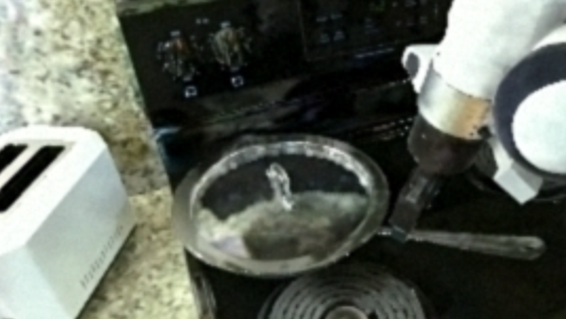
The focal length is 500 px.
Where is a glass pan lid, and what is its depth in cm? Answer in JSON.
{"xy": [256, 195], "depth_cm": 72.0}
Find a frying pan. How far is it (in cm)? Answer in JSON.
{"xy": [524, 252], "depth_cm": 55.7}
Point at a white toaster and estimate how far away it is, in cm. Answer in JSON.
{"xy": [1, 254], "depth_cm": 58.5}
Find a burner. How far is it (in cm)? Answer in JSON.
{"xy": [345, 288], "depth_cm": 65.8}
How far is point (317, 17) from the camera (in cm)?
77.2
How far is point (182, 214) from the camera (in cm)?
70.4
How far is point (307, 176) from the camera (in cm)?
75.1
